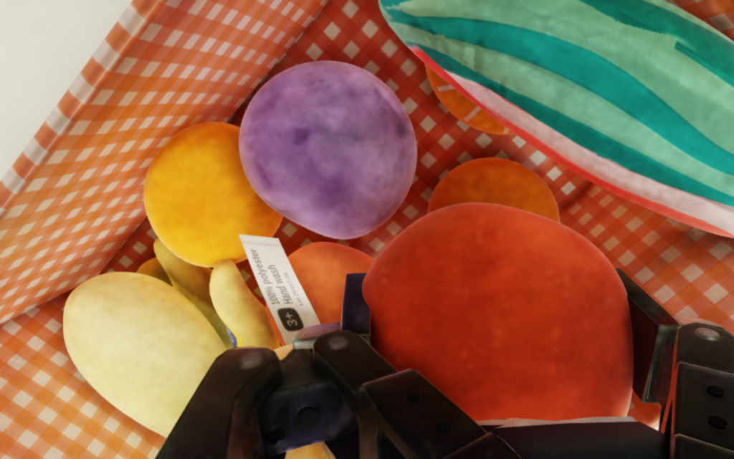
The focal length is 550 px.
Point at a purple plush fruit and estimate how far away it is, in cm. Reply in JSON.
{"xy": [324, 126], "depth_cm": 15.7}
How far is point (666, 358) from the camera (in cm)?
12.7
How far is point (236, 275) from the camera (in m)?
0.199
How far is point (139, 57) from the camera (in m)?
0.135
